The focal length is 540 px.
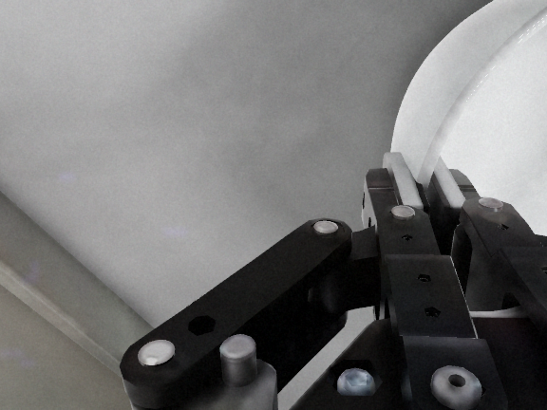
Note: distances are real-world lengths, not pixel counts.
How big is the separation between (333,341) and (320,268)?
0.191m

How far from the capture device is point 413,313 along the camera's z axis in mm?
86

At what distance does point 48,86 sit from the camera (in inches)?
7.74

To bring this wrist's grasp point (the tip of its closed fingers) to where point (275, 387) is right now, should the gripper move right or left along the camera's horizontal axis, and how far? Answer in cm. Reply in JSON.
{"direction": "left", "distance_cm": 4.1}

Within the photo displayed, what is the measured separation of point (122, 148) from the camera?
213mm

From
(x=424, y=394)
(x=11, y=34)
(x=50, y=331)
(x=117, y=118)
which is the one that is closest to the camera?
(x=424, y=394)

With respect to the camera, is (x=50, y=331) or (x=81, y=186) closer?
(x=81, y=186)

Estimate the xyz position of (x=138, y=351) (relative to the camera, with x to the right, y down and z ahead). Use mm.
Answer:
(-22, 24, 87)

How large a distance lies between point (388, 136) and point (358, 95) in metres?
0.024

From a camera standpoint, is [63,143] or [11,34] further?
[63,143]

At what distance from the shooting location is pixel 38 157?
0.692ft

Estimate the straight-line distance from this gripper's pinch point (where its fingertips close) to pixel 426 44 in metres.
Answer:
0.067

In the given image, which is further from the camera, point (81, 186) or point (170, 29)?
point (81, 186)

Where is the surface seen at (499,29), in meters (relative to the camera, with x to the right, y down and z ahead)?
(0.057, -0.044, 0.132)

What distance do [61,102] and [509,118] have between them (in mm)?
174

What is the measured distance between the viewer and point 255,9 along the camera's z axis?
189mm

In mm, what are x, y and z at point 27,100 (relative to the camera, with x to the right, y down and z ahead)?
(-89, -38, 198)

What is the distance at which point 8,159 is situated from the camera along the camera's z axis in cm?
21.0

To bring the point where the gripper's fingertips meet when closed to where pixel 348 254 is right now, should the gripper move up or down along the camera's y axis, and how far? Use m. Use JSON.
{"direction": "down", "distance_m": 0.018}

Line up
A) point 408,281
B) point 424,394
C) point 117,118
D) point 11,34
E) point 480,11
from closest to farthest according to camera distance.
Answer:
1. point 424,394
2. point 408,281
3. point 480,11
4. point 11,34
5. point 117,118

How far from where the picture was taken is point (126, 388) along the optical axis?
0.274ft

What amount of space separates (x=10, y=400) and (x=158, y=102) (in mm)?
178

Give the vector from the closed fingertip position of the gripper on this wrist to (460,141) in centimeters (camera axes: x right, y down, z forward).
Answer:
(3.5, -1.8, 4.9)

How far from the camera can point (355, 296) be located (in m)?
0.120

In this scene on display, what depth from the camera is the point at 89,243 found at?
0.235 metres

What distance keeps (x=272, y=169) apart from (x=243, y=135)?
20 millimetres

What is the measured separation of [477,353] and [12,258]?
0.179 metres
